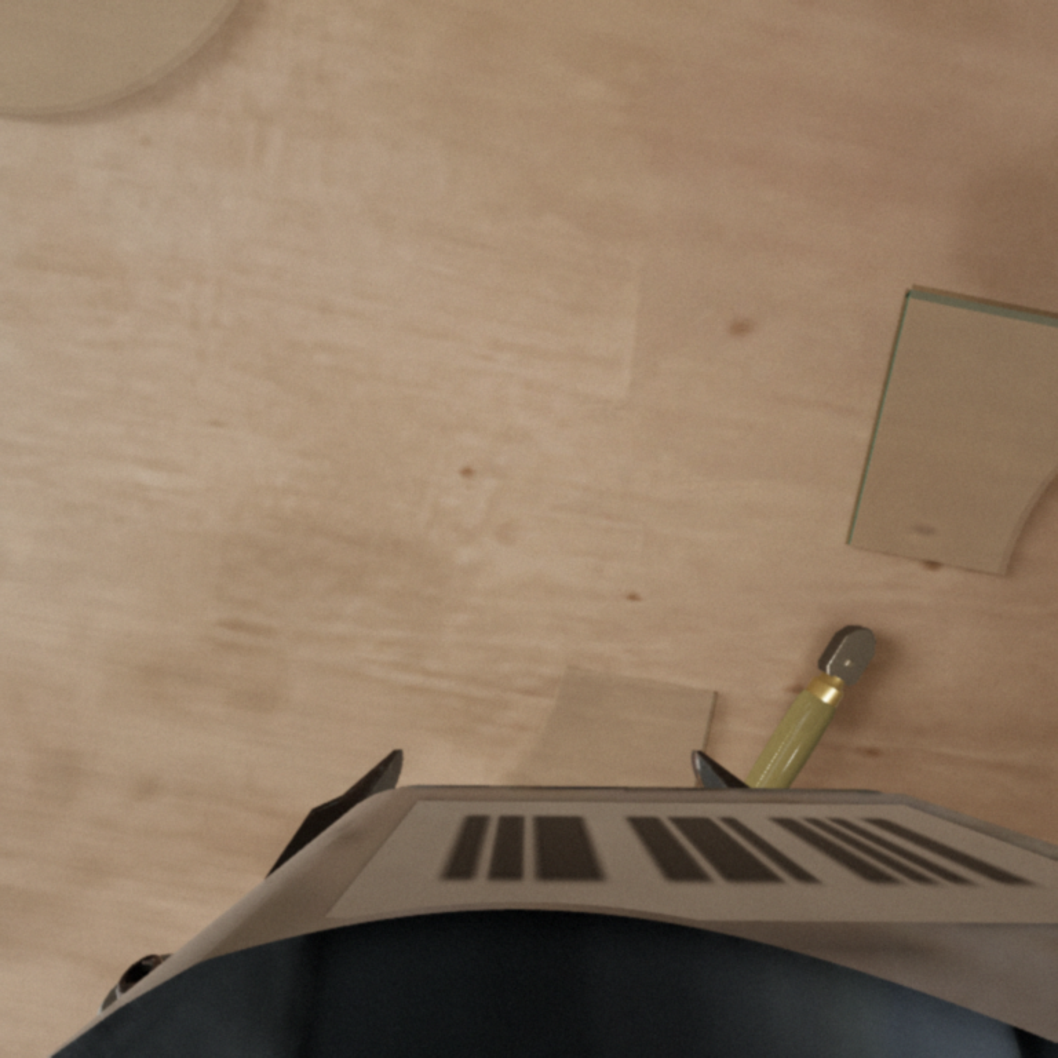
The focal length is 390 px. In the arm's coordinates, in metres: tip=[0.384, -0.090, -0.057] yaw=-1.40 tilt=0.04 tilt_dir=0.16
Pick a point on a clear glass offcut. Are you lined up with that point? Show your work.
Clear glass offcut: at (949, 460)
Where the gripper would land: (542, 686)
Offset right in the picture ≈ 0.182 m
Offset up in the picture ≈ 0.106 m
Picture right, in the arm's axes = (cos(yaw), sin(yaw)) = (cos(-1.40), sin(-1.40)) = (0.170, -0.985)
Picture up, in the arm's axes = (-sin(yaw), cos(yaw)) = (0.985, 0.170)
Move = offset right × picture right + offset up × picture up = 0.182 × (0.170, -0.985) + 0.106 × (0.985, 0.170) = (0.135, -0.161) m
Target = tip + move = (0.384, -0.090) + (0.135, -0.161) = (0.519, -0.251) m
Distance to move = √(0.135² + (-0.161)²) = 0.210 m
Lined up (within 0.02 m)? 0.210 ≥ 0.02, so no
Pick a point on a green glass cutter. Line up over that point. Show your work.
Green glass cutter: at (856, 652)
Where the gripper would land: (542, 686)
Offset right in the picture ≈ 0.138 m
Offset up in the picture ≈ 0.021 m
Picture right, in the arm's axes = (cos(yaw), sin(yaw)) = (cos(-1.40), sin(-1.40)) = (0.170, -0.985)
Picture up, in the arm's axes = (-sin(yaw), cos(yaw)) = (0.985, 0.170)
Move = offset right × picture right + offset up × picture up = 0.138 × (0.170, -0.985) + 0.021 × (0.985, 0.170) = (0.044, -0.132) m
Target = tip + move = (0.384, -0.090) + (0.044, -0.132) = (0.428, -0.222) m
Distance to move = √(0.044² + (-0.132)²) = 0.139 m
Lined up to begin with (within 0.02 m)? 0.139 ≥ 0.02, so no
